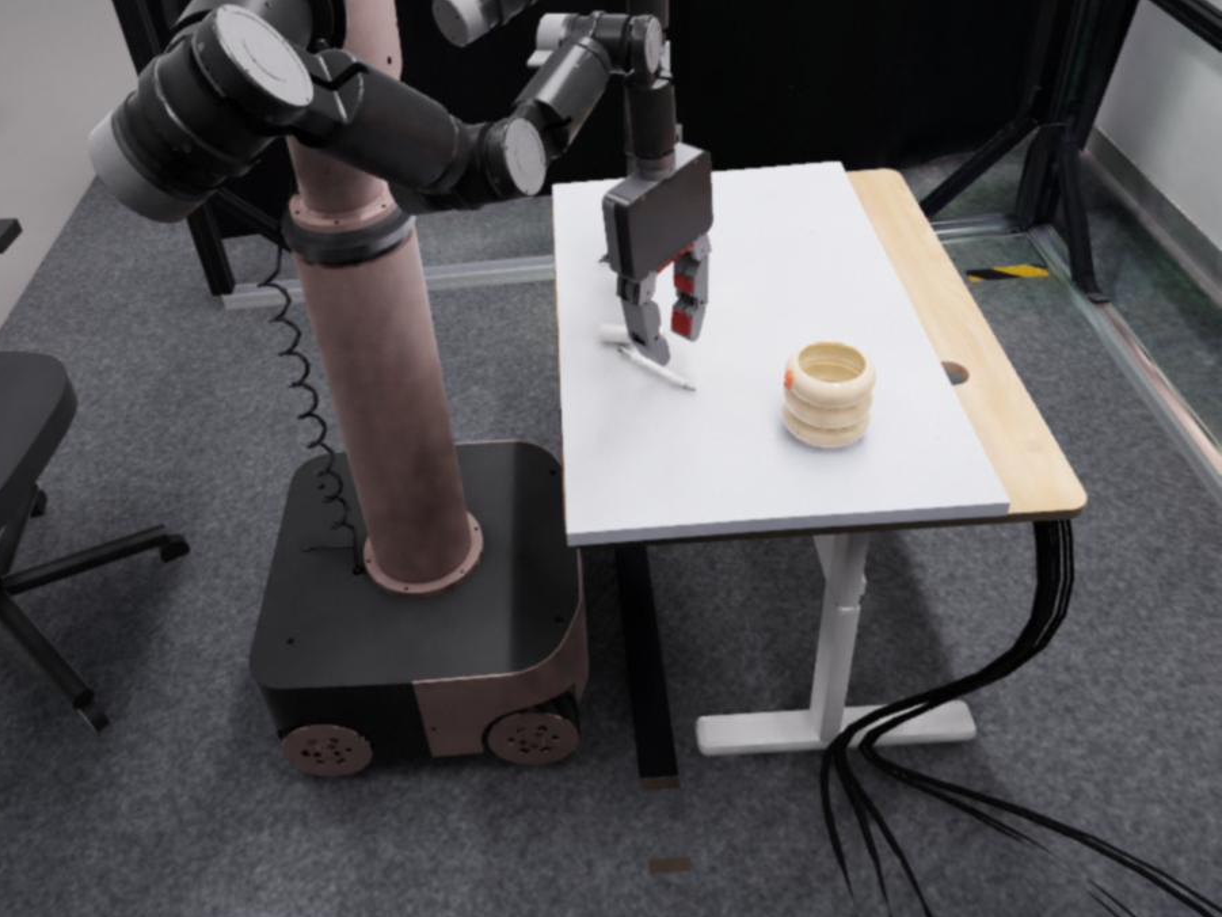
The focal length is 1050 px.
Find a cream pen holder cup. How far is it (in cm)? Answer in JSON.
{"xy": [825, 410], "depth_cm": 121.9}
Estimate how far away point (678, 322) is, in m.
1.36
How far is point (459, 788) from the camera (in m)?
1.62
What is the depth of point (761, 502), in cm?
120.1
